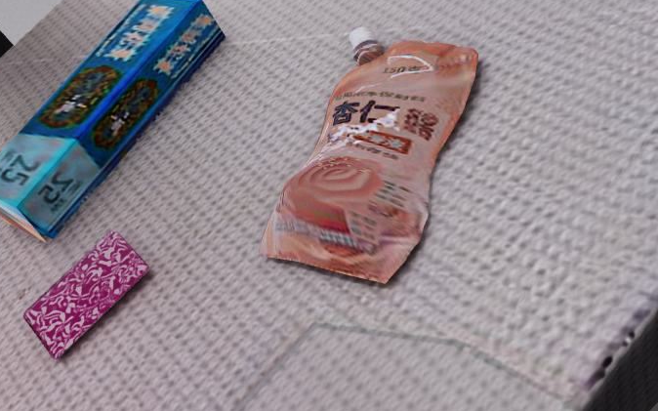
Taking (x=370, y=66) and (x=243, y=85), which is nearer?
(x=370, y=66)

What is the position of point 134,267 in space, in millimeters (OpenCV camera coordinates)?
(-135, 43, 591)

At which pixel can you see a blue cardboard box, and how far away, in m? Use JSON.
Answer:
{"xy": [25, 184], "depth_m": 0.621}

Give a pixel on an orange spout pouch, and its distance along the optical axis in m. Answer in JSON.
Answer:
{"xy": [330, 199], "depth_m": 0.530}

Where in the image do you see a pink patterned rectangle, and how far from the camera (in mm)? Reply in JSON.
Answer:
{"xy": [114, 272], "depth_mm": 596}

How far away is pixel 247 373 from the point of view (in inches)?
20.34

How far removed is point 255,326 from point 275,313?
15 mm

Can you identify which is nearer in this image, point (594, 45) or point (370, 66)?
point (594, 45)

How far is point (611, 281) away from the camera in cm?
46.6

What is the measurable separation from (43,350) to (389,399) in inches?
10.10

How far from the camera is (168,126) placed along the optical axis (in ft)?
2.205

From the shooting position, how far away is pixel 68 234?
643 mm

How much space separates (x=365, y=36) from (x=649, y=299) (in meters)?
0.276

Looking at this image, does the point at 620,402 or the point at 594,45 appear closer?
the point at 620,402

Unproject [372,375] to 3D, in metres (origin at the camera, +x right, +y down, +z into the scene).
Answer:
(0.025, 0.096, 0.486)

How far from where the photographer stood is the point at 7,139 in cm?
74.1

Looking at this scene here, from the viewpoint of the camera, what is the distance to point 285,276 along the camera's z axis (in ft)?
1.795

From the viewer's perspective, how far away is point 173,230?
1.988 feet

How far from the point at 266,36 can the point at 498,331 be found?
333 mm

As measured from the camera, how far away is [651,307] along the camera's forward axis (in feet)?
1.478
